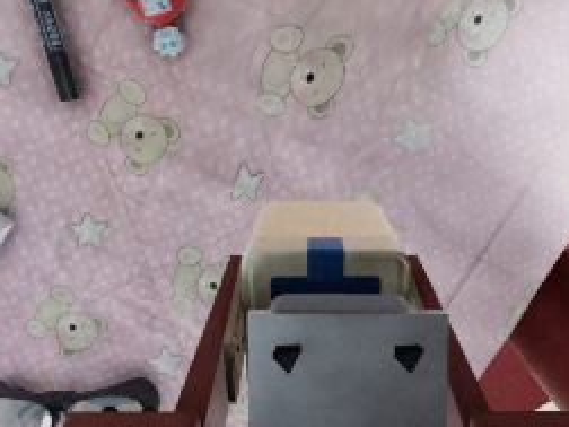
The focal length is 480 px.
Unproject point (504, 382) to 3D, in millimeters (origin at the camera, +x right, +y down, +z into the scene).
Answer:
(367, 280, 779)

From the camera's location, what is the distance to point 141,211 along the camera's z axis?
1.239 ft

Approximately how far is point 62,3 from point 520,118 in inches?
13.10

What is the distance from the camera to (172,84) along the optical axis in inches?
13.71

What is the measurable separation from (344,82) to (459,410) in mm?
274

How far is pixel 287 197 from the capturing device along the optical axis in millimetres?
370

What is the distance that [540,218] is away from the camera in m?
0.362

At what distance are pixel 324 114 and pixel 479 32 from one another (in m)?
0.121

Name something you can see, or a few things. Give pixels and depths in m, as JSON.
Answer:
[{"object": "black marker pen", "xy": [53, 39], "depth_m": 0.328}, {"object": "black glasses", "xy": [14, 423], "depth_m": 0.418}, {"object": "square tin", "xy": [285, 215], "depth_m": 0.164}]

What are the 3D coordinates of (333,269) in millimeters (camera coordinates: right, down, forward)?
(14, 16, 134)

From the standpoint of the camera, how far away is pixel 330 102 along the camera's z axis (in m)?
0.345

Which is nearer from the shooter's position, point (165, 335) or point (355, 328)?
point (355, 328)

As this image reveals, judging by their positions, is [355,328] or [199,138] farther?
[199,138]

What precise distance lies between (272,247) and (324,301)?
5.9cm

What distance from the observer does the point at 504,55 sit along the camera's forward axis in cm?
32.9

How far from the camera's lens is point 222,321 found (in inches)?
5.04

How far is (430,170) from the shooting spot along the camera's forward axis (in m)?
0.356

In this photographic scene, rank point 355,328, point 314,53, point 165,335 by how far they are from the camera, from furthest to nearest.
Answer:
point 165,335, point 314,53, point 355,328
